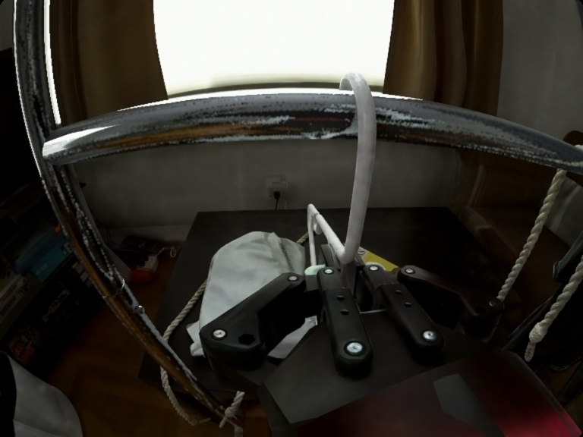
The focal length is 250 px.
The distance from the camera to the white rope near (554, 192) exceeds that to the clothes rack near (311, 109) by 69 millimetres.
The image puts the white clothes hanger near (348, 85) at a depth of 106 millimetres.
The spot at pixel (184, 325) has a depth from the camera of 437 millimetres.
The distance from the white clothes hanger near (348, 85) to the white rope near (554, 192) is 260 millimetres.
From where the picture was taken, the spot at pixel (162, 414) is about 580 millimetres away.
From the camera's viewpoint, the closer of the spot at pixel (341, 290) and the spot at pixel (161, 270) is the spot at pixel (341, 290).
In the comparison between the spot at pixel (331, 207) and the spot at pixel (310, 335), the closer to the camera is the spot at pixel (310, 335).
